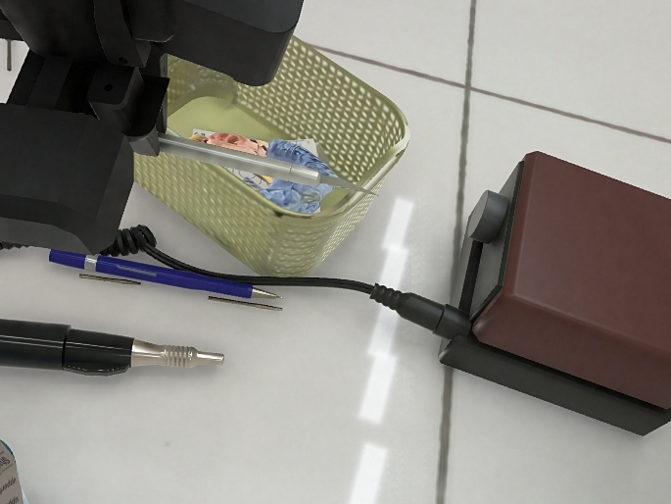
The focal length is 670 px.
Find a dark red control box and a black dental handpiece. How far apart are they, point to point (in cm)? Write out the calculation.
Dark red control box: pixel (568, 329), depth ~ 38.3 cm
Black dental handpiece: pixel (54, 341), depth ~ 37.9 cm
Difference across the image ~ 29.2 cm
Depth difference = 38.3 - 37.9 = 0.4 cm
Straight-line distance = sqrt(difference across the image**2 + depth difference**2) = sqrt(29.2**2 + 0.4**2) = 29.2 cm
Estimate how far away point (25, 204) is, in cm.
21.2
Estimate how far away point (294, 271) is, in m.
0.444
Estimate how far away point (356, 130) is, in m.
0.482
